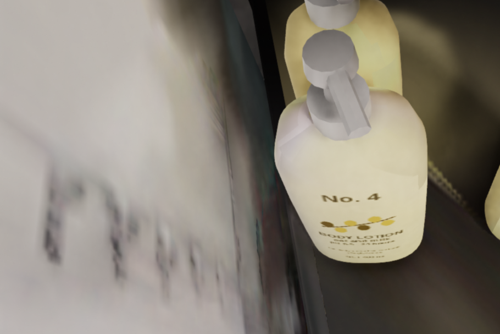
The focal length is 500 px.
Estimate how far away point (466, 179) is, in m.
0.35
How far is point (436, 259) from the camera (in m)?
0.33
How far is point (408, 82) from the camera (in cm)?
39.7
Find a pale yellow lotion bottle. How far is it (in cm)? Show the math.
Location: (370, 174)
Opposite edges: (279, 174), (427, 174)
Size in pixels = 427 - 279 = 148 px
Real size ~ 6.8 cm
Depth = focal length * real size / size in pixels = 500 * 6.8 / 148 = 23.0 cm
